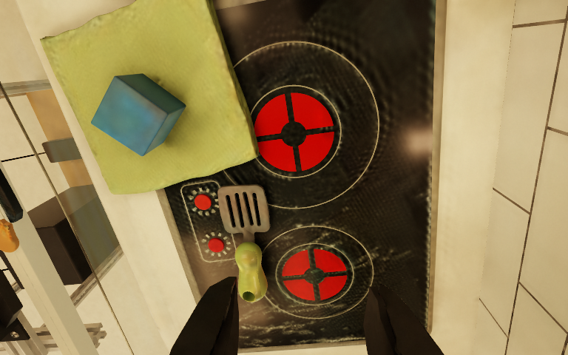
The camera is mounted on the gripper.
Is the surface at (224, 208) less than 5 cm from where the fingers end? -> No.
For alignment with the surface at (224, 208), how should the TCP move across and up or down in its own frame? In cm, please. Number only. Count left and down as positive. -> [+4.9, +1.5]
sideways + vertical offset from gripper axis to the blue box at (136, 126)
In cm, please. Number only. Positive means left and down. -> [+8.4, -5.2]
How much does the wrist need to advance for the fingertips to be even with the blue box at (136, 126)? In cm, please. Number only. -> 6.3
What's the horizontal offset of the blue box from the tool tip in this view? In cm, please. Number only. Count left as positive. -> +8.4
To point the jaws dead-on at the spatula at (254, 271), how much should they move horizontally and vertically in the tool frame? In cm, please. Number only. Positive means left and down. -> [+2.8, +5.8]
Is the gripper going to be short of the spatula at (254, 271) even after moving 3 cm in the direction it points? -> Yes.
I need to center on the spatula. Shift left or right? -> left
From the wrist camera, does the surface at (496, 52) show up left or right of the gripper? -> right
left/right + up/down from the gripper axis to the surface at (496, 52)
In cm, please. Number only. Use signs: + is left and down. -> [-11.4, -8.4]
